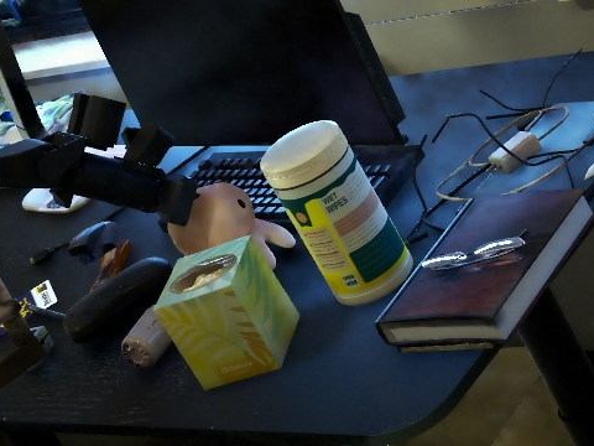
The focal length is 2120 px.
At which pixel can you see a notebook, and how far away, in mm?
(428, 347), 2444 mm

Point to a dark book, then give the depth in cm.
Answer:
(499, 304), 236.5 cm

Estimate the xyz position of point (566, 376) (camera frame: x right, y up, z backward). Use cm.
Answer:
(34.5, -19.6, -271.8)

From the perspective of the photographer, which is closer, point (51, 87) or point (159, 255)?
point (159, 255)

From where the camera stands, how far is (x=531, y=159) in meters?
2.705

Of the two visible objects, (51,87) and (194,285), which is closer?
(194,285)

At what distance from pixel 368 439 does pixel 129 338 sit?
49.2cm

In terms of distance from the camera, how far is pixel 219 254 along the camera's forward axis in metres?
2.628

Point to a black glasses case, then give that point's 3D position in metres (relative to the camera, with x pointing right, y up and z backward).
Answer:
[141, 279], at (-0.213, -0.077, -2.905)

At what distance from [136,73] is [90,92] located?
82.5 cm

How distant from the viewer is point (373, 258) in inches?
102.07

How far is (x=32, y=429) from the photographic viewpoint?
110.62 inches

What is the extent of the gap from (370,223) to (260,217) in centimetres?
37.5

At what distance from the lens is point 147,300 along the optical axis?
9.555 feet

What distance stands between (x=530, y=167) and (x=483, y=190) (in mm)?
66

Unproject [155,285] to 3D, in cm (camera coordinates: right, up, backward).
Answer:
(-19.5, -8.6, -291.0)

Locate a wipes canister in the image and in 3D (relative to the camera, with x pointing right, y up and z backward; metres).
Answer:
[326,228], at (0.035, -0.007, -2.571)

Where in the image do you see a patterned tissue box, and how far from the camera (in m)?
(229, 331), 2.577 m

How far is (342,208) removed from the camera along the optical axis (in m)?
2.561

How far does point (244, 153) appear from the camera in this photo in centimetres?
311.7

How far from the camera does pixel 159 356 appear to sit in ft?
9.064

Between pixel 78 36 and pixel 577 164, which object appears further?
pixel 78 36
